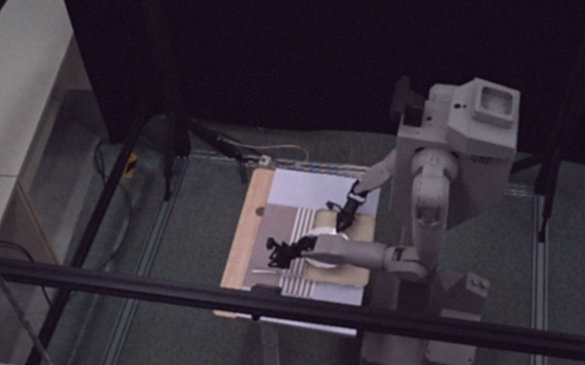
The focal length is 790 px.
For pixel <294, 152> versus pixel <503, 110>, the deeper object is pixel <294, 152>.
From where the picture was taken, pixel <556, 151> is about 409 centimeters away.
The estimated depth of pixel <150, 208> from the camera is 445 centimeters.
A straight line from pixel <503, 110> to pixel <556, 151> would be 167 centimeters long.
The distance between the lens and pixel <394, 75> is 439 centimeters.
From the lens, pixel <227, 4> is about 414 centimeters away.
